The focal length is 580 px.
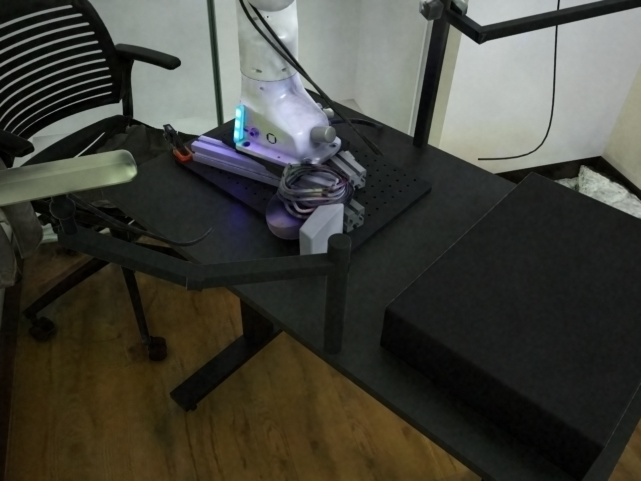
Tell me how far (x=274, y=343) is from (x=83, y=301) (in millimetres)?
654

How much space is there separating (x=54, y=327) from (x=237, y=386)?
0.628m

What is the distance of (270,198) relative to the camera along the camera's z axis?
1.131m

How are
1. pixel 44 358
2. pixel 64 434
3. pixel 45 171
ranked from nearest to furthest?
pixel 45 171, pixel 64 434, pixel 44 358

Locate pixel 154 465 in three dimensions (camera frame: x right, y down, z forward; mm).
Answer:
(-430, 582, 1508)

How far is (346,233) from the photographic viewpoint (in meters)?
1.059

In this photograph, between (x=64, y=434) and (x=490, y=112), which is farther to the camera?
(x=490, y=112)

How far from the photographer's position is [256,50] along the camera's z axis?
1035 millimetres

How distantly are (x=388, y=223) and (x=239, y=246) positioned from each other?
0.280m

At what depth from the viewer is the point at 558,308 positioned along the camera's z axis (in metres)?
0.835

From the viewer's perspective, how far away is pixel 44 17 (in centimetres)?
155.0

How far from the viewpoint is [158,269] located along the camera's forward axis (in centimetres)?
68.4

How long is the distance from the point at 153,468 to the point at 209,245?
2.537 ft

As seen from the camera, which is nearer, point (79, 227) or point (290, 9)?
point (79, 227)

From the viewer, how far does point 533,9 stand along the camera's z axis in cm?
192.3

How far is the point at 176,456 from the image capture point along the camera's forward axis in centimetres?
152.8

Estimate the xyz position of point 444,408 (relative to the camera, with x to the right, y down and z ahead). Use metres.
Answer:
(0.174, 0.234, 0.812)
